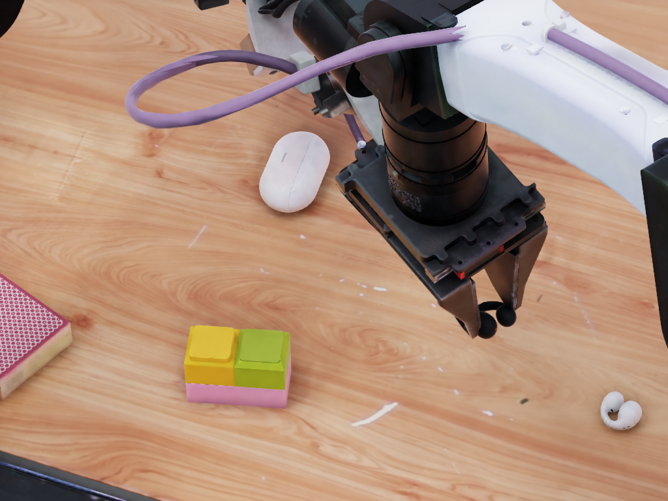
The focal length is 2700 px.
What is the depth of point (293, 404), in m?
1.729
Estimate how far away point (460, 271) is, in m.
1.518
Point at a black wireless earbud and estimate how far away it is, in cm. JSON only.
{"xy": [503, 314], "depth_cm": 160.0}
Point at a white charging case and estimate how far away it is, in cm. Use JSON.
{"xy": [279, 178], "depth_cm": 183.0}
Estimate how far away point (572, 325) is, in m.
1.770
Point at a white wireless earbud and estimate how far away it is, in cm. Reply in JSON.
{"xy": [629, 414], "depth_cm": 170.1}
